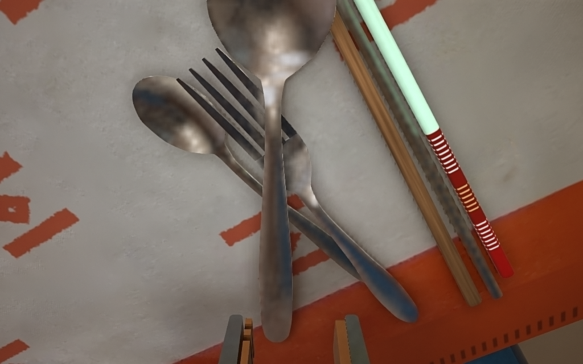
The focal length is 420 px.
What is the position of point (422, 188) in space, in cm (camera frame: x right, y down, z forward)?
(5.4, 0.3, 17.4)

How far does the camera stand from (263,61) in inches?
5.86

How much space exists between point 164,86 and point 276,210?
64 millimetres

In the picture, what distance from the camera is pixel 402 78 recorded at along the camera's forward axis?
152 millimetres

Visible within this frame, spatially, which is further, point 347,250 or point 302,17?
point 347,250

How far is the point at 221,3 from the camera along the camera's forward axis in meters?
0.137

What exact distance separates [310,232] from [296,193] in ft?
0.073

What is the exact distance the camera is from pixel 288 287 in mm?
197

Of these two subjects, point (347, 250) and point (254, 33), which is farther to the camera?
point (347, 250)

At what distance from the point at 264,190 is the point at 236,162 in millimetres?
16

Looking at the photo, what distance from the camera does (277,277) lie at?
0.192 meters

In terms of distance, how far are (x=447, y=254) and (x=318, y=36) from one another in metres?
0.114

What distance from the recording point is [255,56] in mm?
148

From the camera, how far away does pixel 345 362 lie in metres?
0.115

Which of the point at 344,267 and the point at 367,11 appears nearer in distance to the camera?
the point at 367,11

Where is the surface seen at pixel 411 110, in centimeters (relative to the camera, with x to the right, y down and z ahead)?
(4.6, -2.8, 16.0)

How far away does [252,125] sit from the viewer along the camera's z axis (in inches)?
6.35
